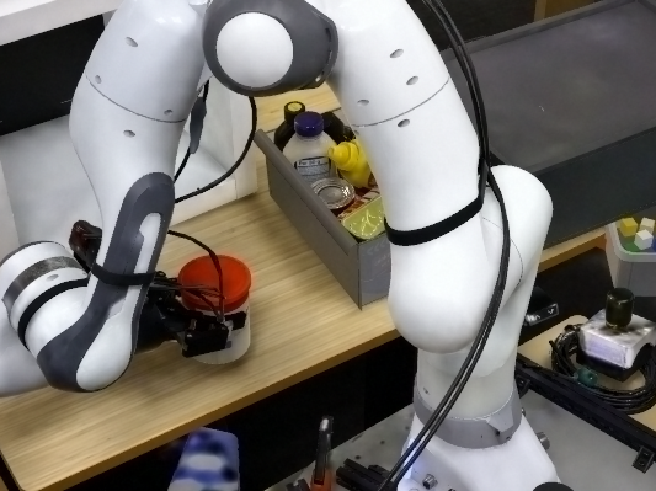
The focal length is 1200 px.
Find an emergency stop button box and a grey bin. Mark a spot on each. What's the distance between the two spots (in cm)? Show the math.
Emergency stop button box: at (628, 345), depth ~ 155.3 cm
Grey bin: at (347, 261), depth ~ 162.6 cm
Difference in the image plane ~ 38.0 cm
Depth difference = 162.6 - 155.3 = 7.3 cm
Total distance = sqrt(difference in the image plane**2 + depth difference**2) = sqrt(38.0**2 + 7.3**2) = 38.7 cm
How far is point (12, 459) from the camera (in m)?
1.44
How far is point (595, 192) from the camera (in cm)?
173.1
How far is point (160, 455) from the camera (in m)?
2.14
